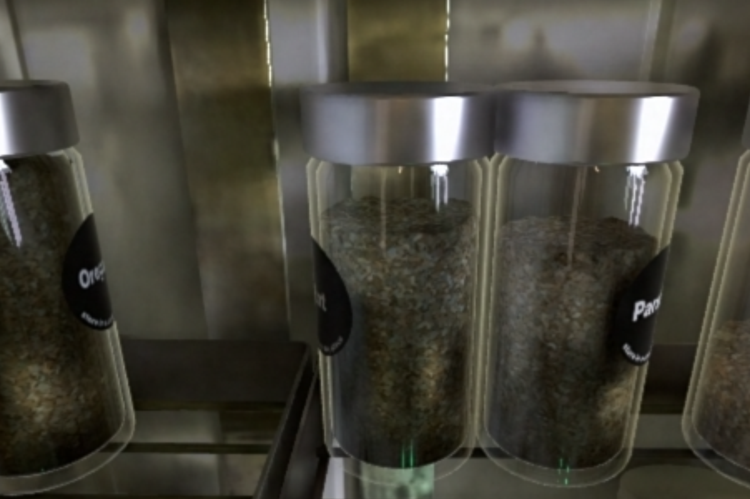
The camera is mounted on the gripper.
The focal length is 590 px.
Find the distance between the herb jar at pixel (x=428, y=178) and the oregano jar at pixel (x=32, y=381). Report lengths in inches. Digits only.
3.9
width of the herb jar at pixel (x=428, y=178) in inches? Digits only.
1.5
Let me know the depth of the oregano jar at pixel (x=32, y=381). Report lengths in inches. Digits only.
5.2
